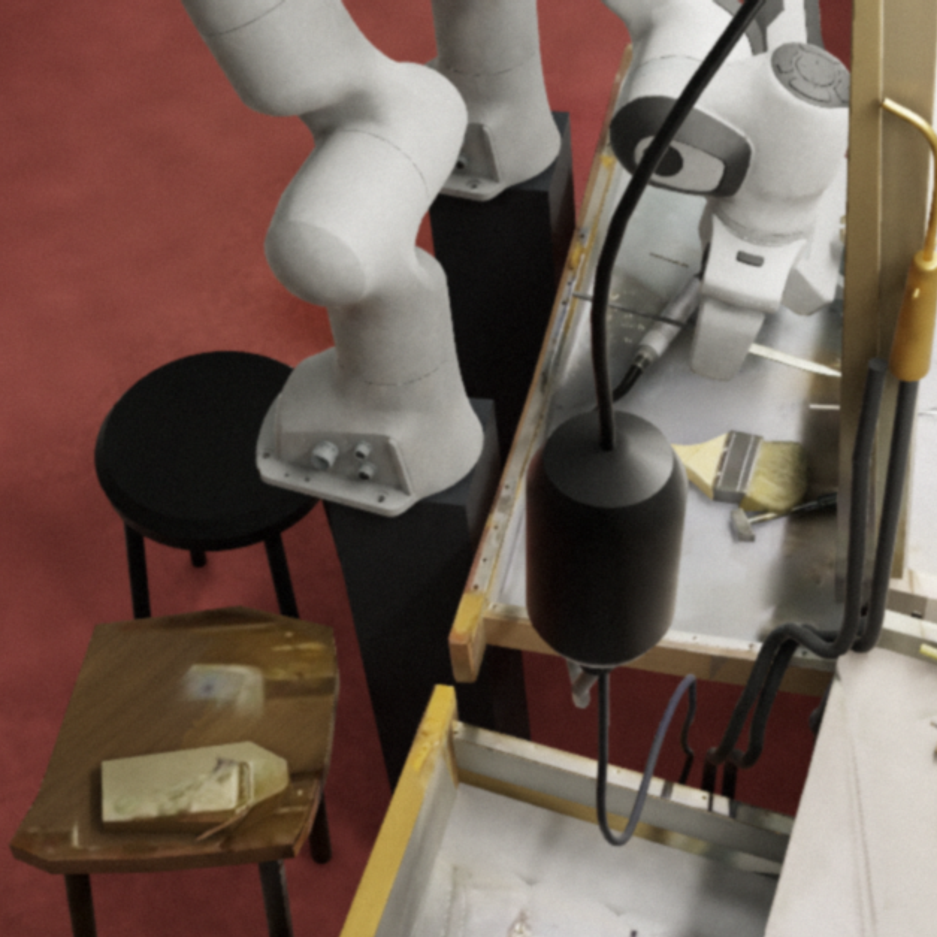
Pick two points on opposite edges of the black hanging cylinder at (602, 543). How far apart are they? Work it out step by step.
Actual size ≈ 8.4 cm
Endpoints: (526, 543), (682, 543)
Size in the image = 682 - 526 = 156 px
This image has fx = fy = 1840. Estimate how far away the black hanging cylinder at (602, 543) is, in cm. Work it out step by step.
Depth = focal length × actual size / size in the image = 1840 × 8.4 / 156 = 99.1 cm
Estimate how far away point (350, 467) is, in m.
1.774
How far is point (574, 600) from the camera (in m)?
1.006
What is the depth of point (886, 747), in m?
1.338
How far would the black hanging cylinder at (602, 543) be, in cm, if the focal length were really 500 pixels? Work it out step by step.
Depth = focal length × actual size / size in the image = 500 × 8.4 / 156 = 26.9 cm
